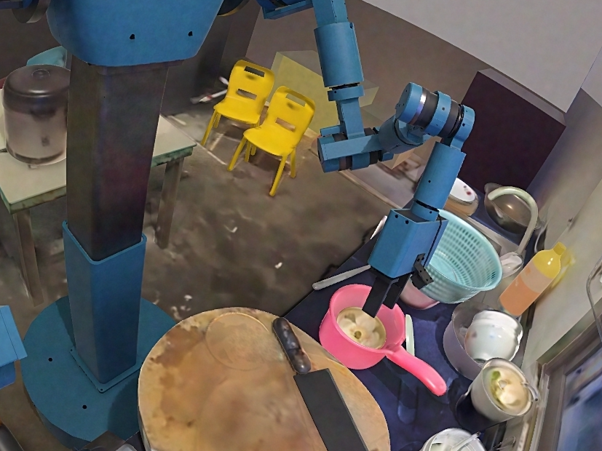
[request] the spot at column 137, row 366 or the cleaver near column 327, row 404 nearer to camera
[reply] The cleaver near column 327, row 404
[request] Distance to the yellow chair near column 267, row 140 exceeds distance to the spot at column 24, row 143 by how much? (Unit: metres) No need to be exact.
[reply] Roughly 1.35 m
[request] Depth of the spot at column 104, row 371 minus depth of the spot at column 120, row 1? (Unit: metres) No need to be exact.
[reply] Roughly 0.60 m
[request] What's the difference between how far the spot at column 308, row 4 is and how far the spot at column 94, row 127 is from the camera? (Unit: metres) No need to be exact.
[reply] Roughly 0.19 m
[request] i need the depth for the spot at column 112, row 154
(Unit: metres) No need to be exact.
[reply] Roughly 0.59 m
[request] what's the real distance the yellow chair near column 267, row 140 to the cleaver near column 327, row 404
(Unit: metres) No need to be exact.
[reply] Roughly 1.98 m
